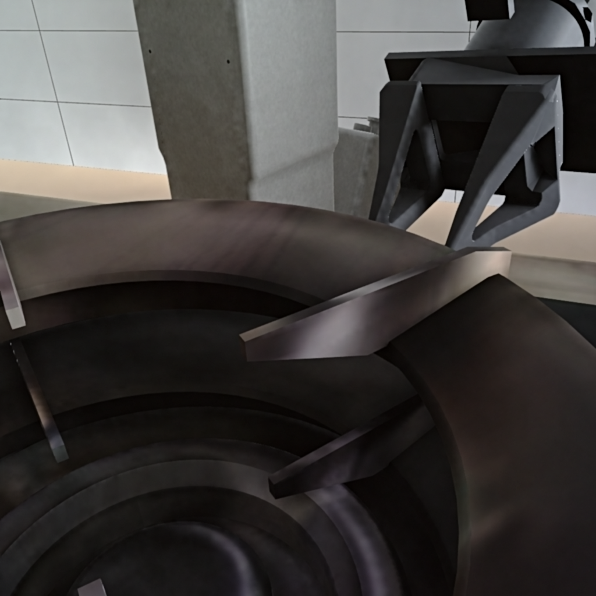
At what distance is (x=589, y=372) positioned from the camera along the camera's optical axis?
0.459ft

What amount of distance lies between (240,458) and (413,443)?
57mm

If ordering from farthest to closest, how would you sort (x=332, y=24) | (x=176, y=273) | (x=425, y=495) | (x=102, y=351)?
1. (x=332, y=24)
2. (x=102, y=351)
3. (x=176, y=273)
4. (x=425, y=495)

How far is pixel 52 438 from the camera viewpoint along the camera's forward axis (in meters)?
0.184

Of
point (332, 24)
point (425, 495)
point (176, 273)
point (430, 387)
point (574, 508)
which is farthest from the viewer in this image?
point (332, 24)

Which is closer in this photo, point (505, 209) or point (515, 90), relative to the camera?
point (515, 90)

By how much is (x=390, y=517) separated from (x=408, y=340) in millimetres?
78

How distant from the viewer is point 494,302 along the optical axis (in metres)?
0.168

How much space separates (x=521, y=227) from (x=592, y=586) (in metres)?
0.207

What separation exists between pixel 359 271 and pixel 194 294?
72mm

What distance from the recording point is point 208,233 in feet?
0.718

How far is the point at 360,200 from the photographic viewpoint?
3.099 feet

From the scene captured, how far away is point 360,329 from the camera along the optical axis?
0.161 meters

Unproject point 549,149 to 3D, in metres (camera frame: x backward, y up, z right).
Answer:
(-0.271, 0.066, 0.111)

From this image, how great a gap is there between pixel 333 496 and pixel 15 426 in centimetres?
11.5

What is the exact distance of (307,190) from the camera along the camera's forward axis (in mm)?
780

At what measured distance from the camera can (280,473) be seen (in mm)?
169

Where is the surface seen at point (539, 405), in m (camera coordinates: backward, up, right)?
(-0.137, -0.024, 0.054)

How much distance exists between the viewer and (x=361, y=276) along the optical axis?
7.52 inches

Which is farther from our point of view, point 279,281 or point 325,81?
point 325,81

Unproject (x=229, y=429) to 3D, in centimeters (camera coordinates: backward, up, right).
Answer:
(-25.0, -5.4, -2.8)

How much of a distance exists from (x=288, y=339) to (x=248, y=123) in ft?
1.807

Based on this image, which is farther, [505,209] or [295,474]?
[505,209]
